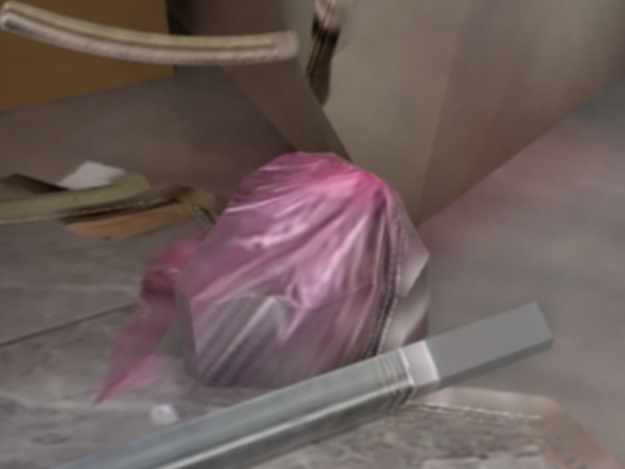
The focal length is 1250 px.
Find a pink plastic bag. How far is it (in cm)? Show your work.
Location: (353, 254)
Endpoints: (176, 308), (414, 226)
Size in pixels = sqrt((414 - 176)^2 + (308 - 226)^2) = 252 px
True size: about 14.6 cm
Distance from the camera = focal length * true size / size in pixels = 1250 * 14.6 / 252 = 72.4 cm
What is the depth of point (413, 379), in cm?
71.5
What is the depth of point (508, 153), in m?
0.934
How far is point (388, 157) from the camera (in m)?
0.831
